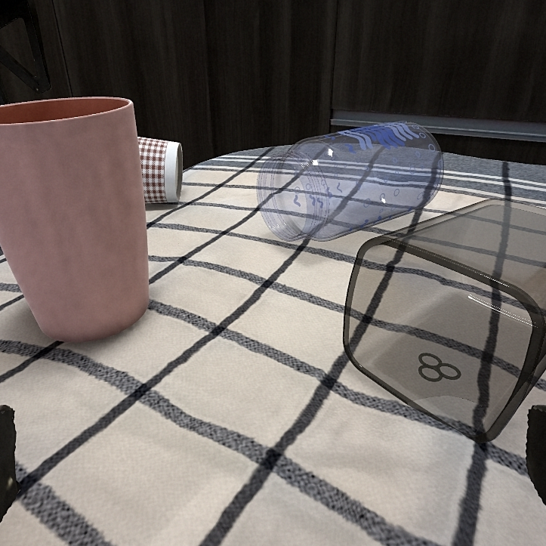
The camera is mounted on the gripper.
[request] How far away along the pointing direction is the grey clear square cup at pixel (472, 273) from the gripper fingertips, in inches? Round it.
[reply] 2
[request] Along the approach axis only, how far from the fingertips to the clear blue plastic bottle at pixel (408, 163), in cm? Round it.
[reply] 20
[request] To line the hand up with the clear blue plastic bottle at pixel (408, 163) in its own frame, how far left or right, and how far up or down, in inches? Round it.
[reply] 4 to the right and 3 up
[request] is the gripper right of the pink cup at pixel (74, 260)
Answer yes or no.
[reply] yes
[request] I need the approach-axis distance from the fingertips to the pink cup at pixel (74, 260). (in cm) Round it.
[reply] 10
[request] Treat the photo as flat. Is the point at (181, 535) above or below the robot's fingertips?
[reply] below
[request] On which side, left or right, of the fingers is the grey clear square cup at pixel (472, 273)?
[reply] right
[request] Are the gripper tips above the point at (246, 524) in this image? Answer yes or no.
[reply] yes
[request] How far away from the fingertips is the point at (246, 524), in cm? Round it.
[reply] 7
